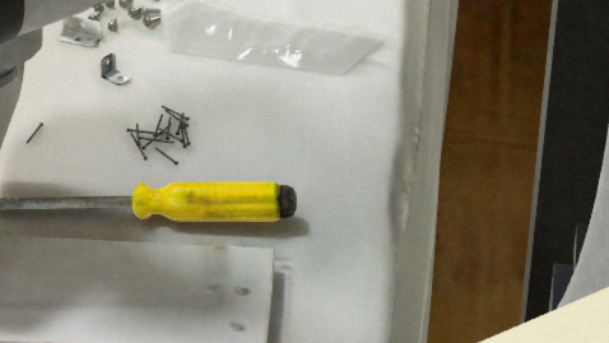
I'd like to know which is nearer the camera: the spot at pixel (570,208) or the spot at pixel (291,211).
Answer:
the spot at pixel (291,211)
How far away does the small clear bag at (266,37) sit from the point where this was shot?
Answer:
1.61 m
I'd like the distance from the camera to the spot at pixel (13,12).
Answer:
1.17 m
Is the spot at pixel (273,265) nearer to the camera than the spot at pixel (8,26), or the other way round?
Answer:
the spot at pixel (8,26)
